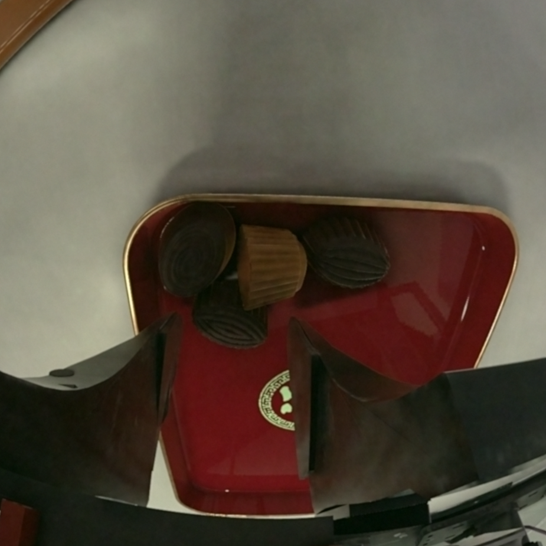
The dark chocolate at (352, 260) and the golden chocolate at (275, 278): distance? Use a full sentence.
The dark chocolate at (352, 260) and the golden chocolate at (275, 278) sit about 3.0 cm from each other.
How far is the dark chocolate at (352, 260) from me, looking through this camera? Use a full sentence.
The depth of the dark chocolate at (352, 260) is 13.0 cm.
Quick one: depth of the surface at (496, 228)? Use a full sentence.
The distance between the lens and the surface at (496, 228) is 13.6 cm.
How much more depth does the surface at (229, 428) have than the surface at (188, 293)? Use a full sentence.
Measured from the camera, the surface at (229, 428) sits behind the surface at (188, 293) by 6.2 cm.
